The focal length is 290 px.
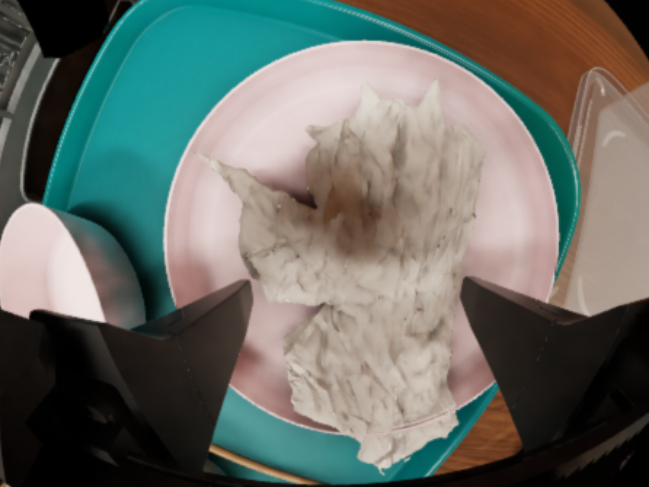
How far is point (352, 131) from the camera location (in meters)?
0.11

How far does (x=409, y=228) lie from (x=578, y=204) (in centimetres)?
10.6

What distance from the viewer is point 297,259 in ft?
0.34

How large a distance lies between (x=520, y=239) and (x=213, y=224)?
15.6 centimetres

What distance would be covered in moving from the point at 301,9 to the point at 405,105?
8.0 centimetres

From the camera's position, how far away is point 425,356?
12.8 centimetres

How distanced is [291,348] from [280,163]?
0.283 feet

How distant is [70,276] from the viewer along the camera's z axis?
0.14m

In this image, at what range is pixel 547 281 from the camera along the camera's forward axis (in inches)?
4.43

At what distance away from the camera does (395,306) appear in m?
0.12

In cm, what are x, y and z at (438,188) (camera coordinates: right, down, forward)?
(4.5, -2.2, 10.8)

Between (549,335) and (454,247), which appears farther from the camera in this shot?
(454,247)

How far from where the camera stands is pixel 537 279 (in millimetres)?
119

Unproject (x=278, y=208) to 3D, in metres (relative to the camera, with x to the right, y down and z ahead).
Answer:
(-0.016, -0.012, 0.101)

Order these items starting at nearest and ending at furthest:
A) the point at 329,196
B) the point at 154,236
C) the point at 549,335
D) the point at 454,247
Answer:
the point at 549,335
the point at 329,196
the point at 454,247
the point at 154,236

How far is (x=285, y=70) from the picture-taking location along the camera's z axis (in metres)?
0.11

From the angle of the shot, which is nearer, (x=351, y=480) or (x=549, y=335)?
(x=549, y=335)
